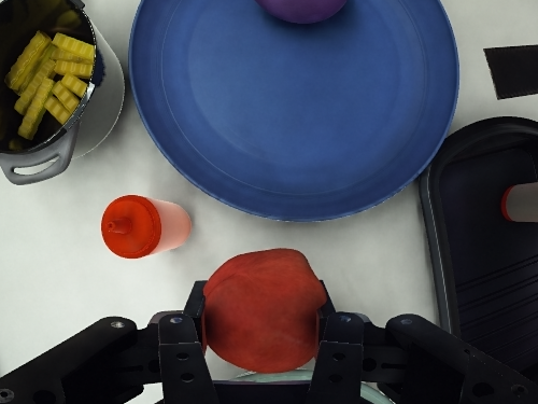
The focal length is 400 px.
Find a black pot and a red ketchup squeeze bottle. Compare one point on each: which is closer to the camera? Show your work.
Black pot: at (94, 123), depth ≈ 25.4 cm
Red ketchup squeeze bottle: at (151, 227), depth ≈ 20.0 cm
Depths: 20.0 < 25.4
Closer to the camera: red ketchup squeeze bottle
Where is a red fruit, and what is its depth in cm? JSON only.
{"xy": [248, 316], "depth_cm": 12.6}
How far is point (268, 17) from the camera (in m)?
0.314
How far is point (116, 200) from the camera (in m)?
0.206
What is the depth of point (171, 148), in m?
0.276
